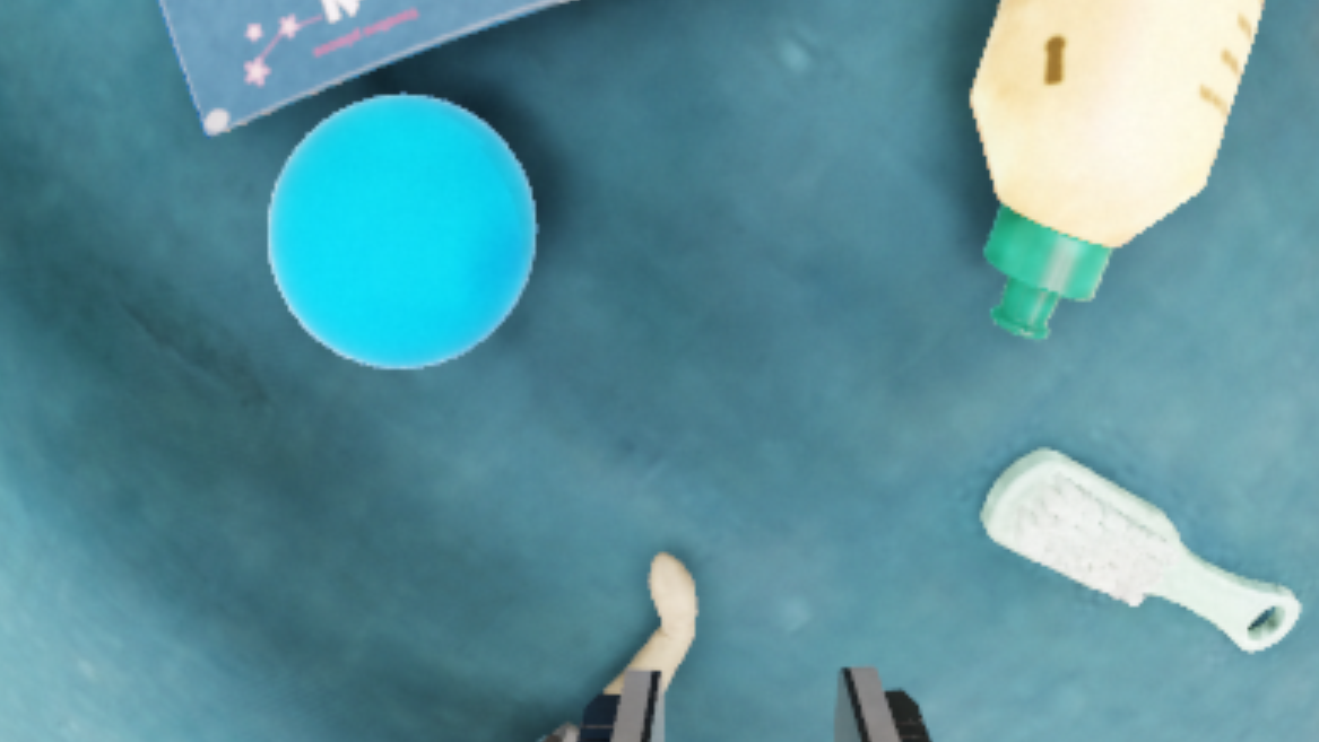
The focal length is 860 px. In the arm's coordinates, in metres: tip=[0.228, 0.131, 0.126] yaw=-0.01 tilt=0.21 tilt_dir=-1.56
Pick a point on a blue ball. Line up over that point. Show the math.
Blue ball: at (395, 221)
Going straight down, the gripper lands at: (738, 452)
Offset right in the image: about -0.069 m
Offset up in the image: about 0.087 m
Image right, in the arm's axes = (cos(yaw), sin(yaw)) = (cos(-0.01), sin(-0.01)) = (1.000, -0.010)
Image up, in the arm's axes = (-sin(yaw), cos(yaw)) = (0.010, 1.000)
Move = offset right * image right + offset up * image up = -0.069 * (1.000, -0.010) + 0.087 * (0.010, 1.000) = (-0.068, 0.088) m
Goal = tip + move = (0.228, 0.131) + (-0.068, 0.088) = (0.160, 0.219) m
Length of the move = sqrt((-0.068)^2 + 0.088^2) = 0.111 m
Already lined up (within 0.02 m)? 0.111 >= 0.02, so no
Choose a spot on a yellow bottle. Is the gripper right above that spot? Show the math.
Yellow bottle: at (1076, 143)
Going straight down, the gripper lands at: (738, 452)
Offset right in the image: about 0.065 m
Offset up in the image: about 0.102 m
Image right, in the arm's axes = (cos(yaw), sin(yaw)) = (cos(-0.01), sin(-0.01)) = (1.000, -0.010)
Image up, in the arm's axes = (-sin(yaw), cos(yaw)) = (0.010, 1.000)
Move = offset right * image right + offset up * image up = 0.065 * (1.000, -0.010) + 0.102 * (0.010, 1.000) = (0.066, 0.101) m
Goal = tip + move = (0.228, 0.131) + (0.066, 0.101) = (0.294, 0.232) m
Length of the move = sqrt(0.066^2 + 0.101^2) = 0.121 m
Lined up (within 0.02 m)? 0.121 >= 0.02, so no
